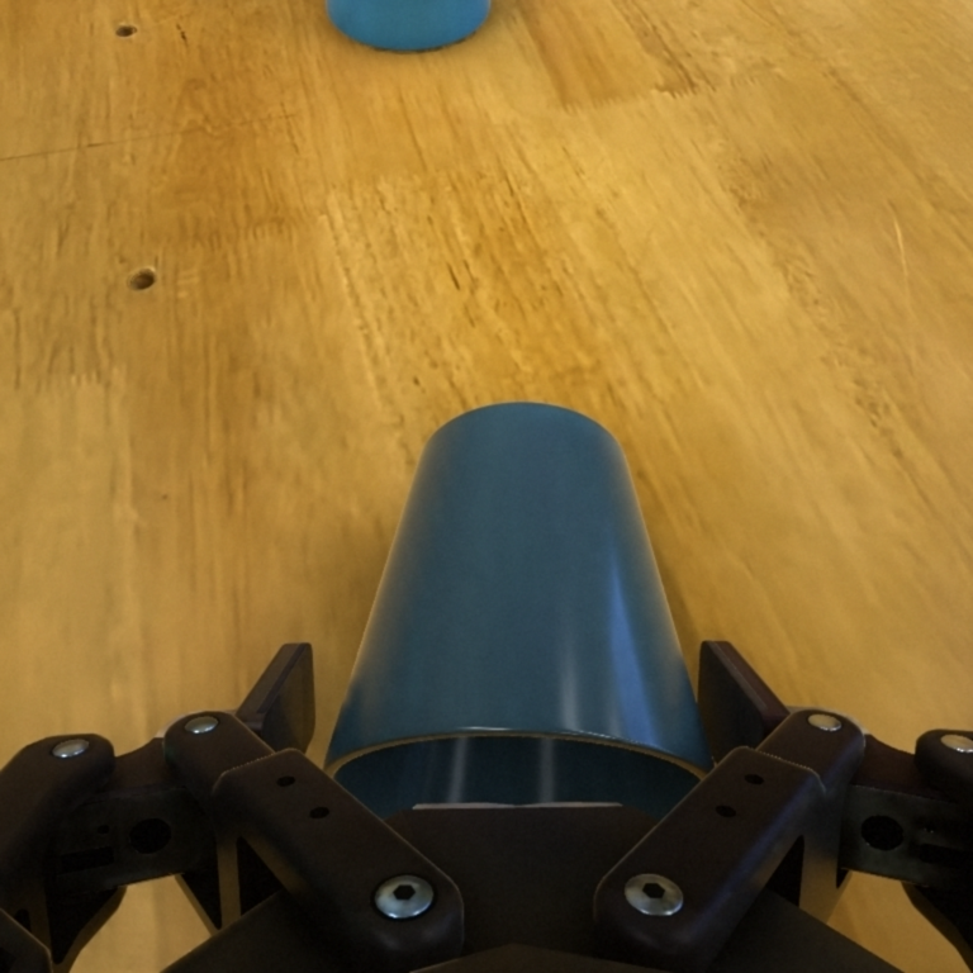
Up or down in image to aim the fingers at the surface at column 352, row 38 = up
the surface at column 492, row 197 vertical displacement from TCP boresight, wrist camera (centimetres) = 13.2 up
alignment offset from the tool axis to the surface at column 867, row 376 (centimetres) = 12.4 right, 6.4 up
forward gap from the gripper tips along the gripper's axis to the surface at column 352, row 38 (centimetres) = 20.1
lateral gap from the jaws to the surface at column 492, row 197 (centimetres) = 0.2 left
the surface at column 352, row 38 offset from gripper (L/R) (centimetres) = 6.5 left
TCP to the surface at column 867, row 376 along tool axis (centimetres) = 8.4
